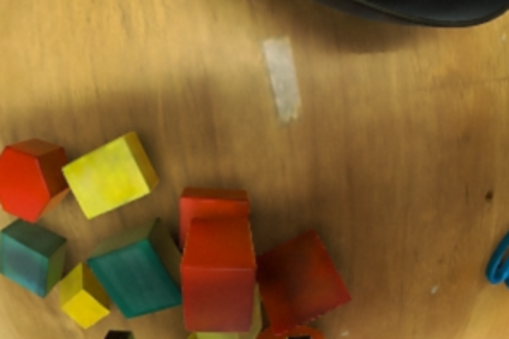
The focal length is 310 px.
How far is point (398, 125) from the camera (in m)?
0.150
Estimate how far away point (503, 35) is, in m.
0.142
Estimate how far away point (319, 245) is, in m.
0.148
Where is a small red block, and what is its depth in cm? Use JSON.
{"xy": [235, 209], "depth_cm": 13.8}
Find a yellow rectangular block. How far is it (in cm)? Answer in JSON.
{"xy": [93, 185], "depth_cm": 13.3}
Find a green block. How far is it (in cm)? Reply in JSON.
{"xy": [153, 262], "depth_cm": 13.1}
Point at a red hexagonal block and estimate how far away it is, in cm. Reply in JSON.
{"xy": [41, 184], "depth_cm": 12.4}
